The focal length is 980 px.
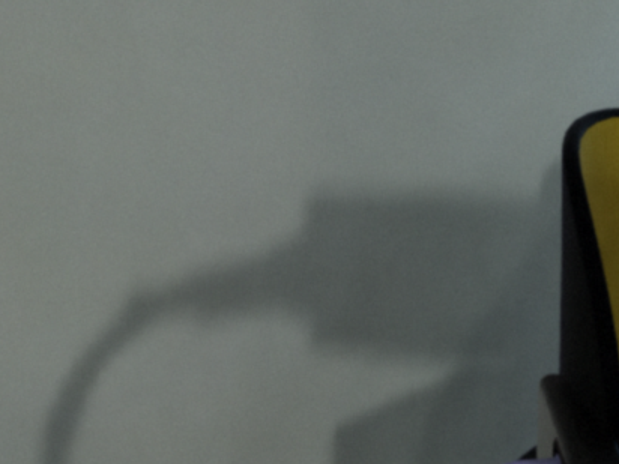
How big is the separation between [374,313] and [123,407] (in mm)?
71

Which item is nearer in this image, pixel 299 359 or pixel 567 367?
pixel 567 367

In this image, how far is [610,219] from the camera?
0.205 metres

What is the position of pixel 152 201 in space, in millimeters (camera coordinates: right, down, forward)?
(-34, -7, 217)

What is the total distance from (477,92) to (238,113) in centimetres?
7.3

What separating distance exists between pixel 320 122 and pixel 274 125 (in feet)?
0.043

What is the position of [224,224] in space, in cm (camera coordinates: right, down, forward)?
(-1.9, -0.2, 22.8)

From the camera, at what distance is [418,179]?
0.845ft

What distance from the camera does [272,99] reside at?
0.229m

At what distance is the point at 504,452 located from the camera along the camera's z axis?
29.6 centimetres

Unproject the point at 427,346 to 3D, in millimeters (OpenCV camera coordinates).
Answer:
(33, 32, 270)

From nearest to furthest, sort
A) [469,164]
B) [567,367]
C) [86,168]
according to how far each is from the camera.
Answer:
1. [567,367]
2. [86,168]
3. [469,164]

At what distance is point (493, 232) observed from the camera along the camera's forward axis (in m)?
0.276

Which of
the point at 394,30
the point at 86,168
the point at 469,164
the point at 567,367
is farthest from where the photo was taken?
the point at 469,164

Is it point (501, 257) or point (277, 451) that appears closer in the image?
point (277, 451)

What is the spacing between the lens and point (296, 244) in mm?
240

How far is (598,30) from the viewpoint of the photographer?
0.285m

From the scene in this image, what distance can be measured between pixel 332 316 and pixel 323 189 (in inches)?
1.30

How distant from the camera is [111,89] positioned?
20.8 cm

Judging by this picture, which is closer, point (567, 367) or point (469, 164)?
point (567, 367)

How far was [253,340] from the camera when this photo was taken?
238 millimetres

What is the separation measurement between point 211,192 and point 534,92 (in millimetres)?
104
